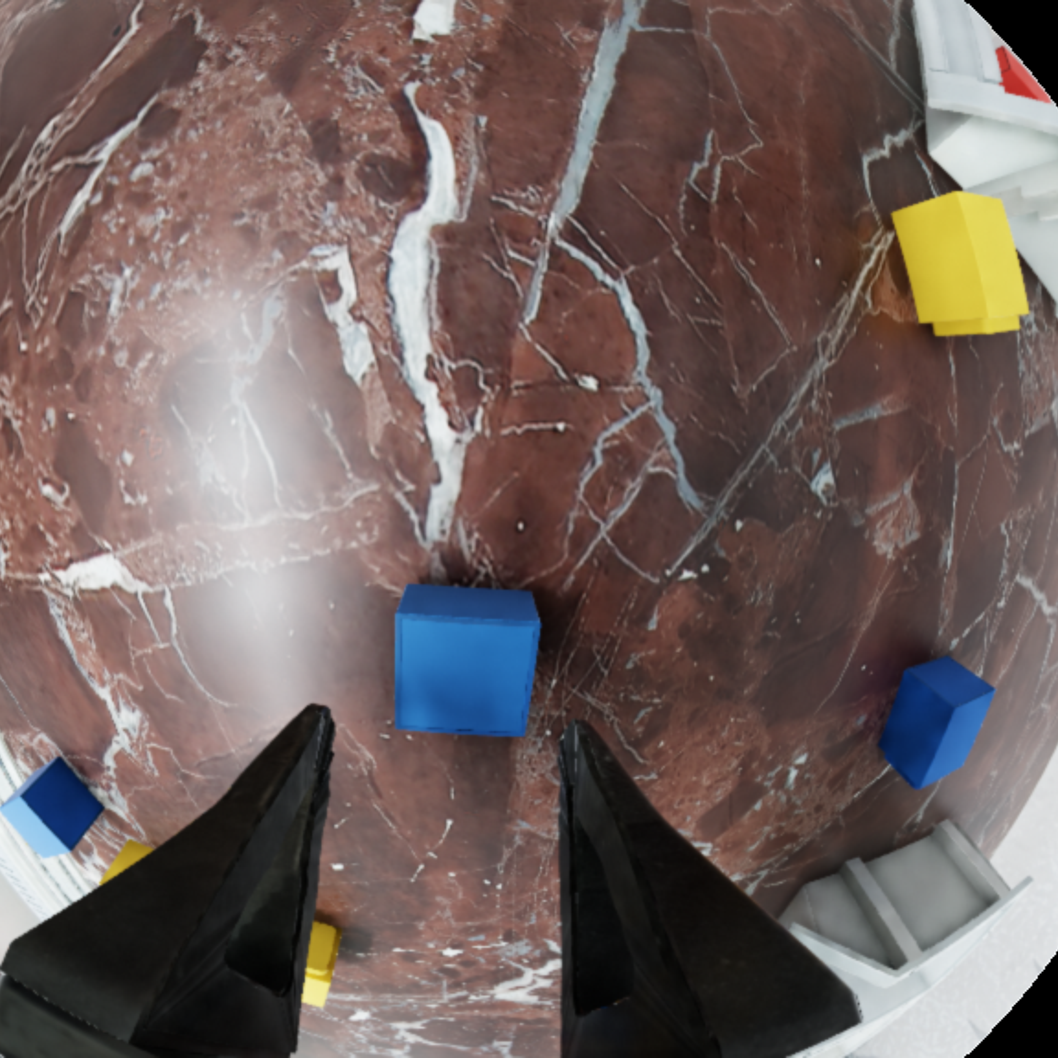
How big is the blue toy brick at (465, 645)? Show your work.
True size: about 3.6 cm
Edges: (460, 734), (469, 588)
Size in pixels = sqrt((469 - 460)^2 + (734 - 588)^2) = 146 px
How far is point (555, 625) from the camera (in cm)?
13.3
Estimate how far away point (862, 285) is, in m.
0.106
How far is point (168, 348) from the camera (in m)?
0.115
